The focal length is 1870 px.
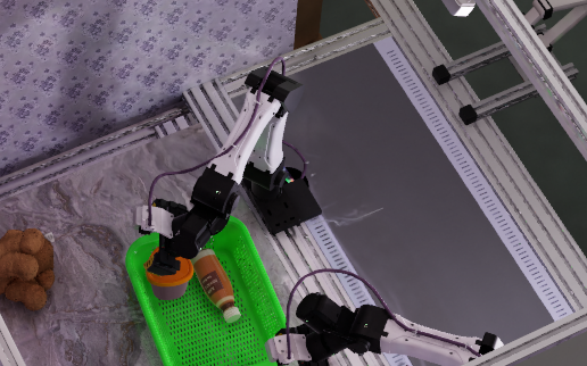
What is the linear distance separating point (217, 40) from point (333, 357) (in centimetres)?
74.8

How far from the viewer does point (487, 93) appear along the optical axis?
5.168m

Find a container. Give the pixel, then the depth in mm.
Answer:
(159, 294), 3875 mm

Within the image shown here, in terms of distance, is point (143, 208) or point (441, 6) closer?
point (143, 208)

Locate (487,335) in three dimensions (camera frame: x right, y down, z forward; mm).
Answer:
(355, 280, 3424)

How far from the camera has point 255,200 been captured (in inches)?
158.05

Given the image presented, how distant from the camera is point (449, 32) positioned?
17.287 feet

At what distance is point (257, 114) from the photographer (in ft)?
11.904

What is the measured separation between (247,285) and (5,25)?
743 millimetres

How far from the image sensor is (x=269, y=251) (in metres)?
3.981

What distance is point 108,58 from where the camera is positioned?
393.5cm

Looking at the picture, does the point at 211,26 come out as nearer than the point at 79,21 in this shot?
No

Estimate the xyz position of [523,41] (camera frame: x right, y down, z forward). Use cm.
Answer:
(37.8, -23.2, 306.7)

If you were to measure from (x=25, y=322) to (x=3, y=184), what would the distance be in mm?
368

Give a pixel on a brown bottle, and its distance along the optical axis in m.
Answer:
(205, 272), 3.882 m

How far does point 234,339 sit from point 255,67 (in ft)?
2.253

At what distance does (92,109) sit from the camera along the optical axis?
4.064 metres

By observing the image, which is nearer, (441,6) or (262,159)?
(262,159)

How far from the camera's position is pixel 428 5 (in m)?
5.314
